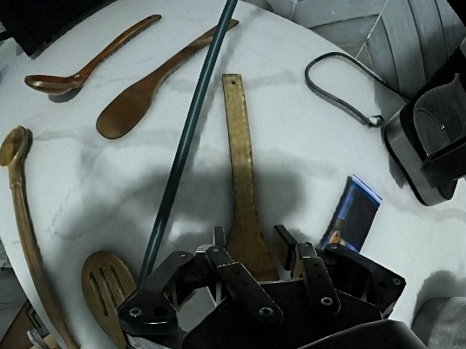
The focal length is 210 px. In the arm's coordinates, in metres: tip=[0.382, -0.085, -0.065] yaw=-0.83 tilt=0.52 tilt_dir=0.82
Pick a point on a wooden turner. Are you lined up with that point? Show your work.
Wooden turner: at (253, 244)
Where the gripper would land: (244, 237)
Error right in the image ≈ 0.008 m
Error up in the image ≈ -0.007 m
Image right, in the arm's axes = (cos(yaw), sin(yaw)) = (cos(-0.83), sin(-0.83)) = (0.675, -0.738)
Image up, in the arm's axes = (-sin(yaw), cos(yaw)) = (0.738, 0.675)
Move = error right × image right + error up × image up = 0.008 × (0.675, -0.738) + (-0.007) × (0.738, 0.675) = (0.000, -0.011) m
Goal = tip + move = (0.382, -0.085) + (0.000, -0.011) = (0.382, -0.096) m
Length of the move = √(0.000² + (-0.011)²) = 0.011 m
Lined up (within 0.02 m)? 0.011 < 0.02, so yes
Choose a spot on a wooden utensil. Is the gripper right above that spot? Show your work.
Wooden utensil: at (145, 89)
Where the gripper would land: (244, 237)
Error right in the image ≈ -0.113 m
Error up in the image ≈ 0.178 m
Image right, in the arm's axes = (cos(yaw), sin(yaw)) = (cos(-0.83), sin(-0.83)) = (0.675, -0.738)
Image up, in the arm's axes = (-sin(yaw), cos(yaw)) = (0.738, 0.675)
Move = error right × image right + error up × image up = -0.113 × (0.675, -0.738) + 0.178 × (0.738, 0.675) = (0.055, 0.204) m
Goal = tip + move = (0.382, -0.085) + (0.055, 0.204) = (0.437, 0.119) m
Length of the move = √(0.055² + 0.204²) = 0.211 m
Lined up (within 0.02 m)? 0.211 ≥ 0.02, so no
